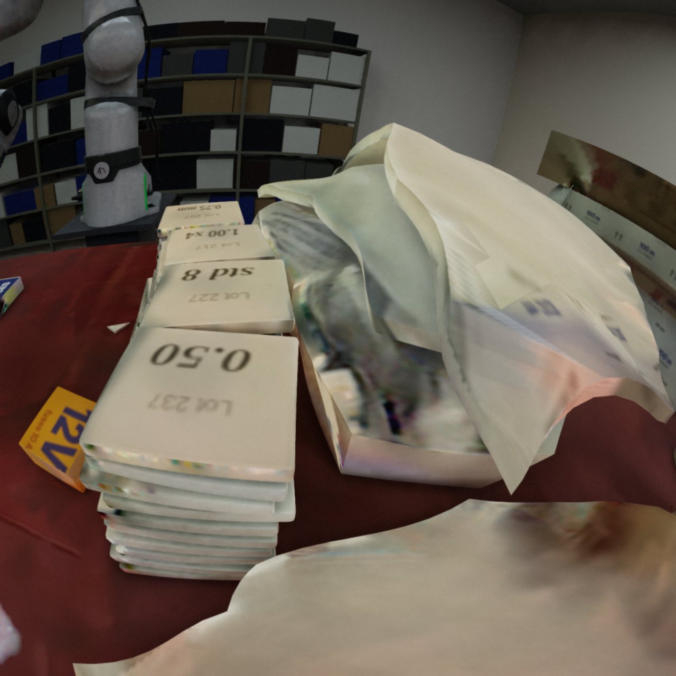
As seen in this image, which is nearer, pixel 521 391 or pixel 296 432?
pixel 521 391

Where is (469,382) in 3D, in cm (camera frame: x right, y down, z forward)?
(5.5, 1.8, 12.8)

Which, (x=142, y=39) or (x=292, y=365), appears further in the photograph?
(x=142, y=39)

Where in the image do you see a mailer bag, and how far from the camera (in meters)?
(517, 306), 0.143 meters

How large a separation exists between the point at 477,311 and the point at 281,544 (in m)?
0.172

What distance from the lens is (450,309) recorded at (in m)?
0.132

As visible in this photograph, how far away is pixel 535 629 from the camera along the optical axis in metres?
0.069

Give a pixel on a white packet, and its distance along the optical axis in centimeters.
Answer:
(248, 390), 13.6 centimeters

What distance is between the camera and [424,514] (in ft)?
0.660

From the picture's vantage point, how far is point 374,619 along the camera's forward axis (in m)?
0.075

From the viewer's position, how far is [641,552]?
0.310 ft

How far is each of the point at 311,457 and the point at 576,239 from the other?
0.309 metres

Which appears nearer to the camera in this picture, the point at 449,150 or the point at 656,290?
the point at 449,150

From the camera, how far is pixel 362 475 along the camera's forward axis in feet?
0.714

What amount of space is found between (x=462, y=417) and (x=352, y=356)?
72 millimetres

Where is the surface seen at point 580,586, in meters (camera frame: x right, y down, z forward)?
(0.115, 0.117, 0.094)

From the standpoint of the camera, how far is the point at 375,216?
0.218m

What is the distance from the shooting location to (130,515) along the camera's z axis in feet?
0.377

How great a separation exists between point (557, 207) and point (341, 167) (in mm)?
256
